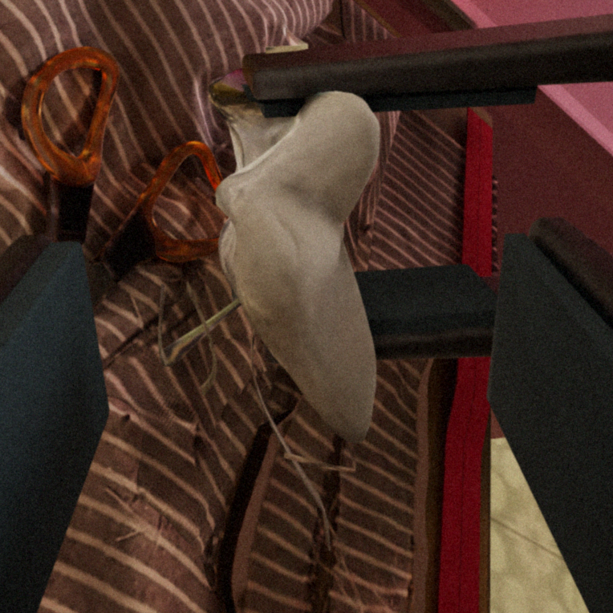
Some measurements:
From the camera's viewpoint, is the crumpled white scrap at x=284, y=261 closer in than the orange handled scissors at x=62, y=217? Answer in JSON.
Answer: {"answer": true}
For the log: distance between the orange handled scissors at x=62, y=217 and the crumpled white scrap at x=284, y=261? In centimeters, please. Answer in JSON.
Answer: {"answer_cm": 17.0}
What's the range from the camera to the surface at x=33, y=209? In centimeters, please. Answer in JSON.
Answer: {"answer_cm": 23.6}
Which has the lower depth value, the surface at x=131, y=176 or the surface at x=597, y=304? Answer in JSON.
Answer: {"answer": "surface at x=597, y=304"}
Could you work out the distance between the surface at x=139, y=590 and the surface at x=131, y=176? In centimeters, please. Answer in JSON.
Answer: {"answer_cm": 15.4}
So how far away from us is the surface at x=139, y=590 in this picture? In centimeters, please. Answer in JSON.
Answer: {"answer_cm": 20.7}
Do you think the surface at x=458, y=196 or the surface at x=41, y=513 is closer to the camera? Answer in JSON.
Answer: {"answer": "surface at x=41, y=513"}
